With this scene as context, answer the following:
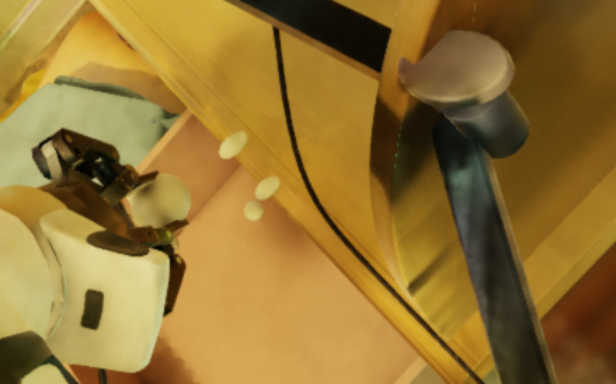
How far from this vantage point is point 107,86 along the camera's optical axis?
4.127ft

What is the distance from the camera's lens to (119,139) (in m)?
1.202

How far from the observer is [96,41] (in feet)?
4.479

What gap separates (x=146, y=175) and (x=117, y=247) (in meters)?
0.190

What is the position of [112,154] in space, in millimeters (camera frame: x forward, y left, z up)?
(662, 131, 25)

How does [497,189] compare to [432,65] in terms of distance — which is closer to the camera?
[432,65]

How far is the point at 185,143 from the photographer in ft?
3.001

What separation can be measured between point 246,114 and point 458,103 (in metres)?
0.401

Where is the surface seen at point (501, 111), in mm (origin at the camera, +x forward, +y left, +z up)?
(442, -86, 36)

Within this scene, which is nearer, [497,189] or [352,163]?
[497,189]

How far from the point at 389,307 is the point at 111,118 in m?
0.613

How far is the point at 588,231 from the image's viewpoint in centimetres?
65.3

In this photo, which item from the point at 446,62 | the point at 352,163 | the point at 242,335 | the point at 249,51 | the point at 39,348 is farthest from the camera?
the point at 242,335

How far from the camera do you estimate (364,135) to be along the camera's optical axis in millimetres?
746

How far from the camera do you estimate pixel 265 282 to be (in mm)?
943

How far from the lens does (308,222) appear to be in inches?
29.76

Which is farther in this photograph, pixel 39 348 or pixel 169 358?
pixel 169 358

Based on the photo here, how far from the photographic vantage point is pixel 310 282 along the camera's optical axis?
922 millimetres

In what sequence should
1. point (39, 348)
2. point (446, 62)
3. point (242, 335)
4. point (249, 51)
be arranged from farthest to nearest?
point (242, 335)
point (249, 51)
point (39, 348)
point (446, 62)

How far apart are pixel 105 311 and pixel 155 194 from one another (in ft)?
0.653

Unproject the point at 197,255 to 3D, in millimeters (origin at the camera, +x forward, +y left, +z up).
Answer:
(986, 110, -64)

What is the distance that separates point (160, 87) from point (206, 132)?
0.401 meters
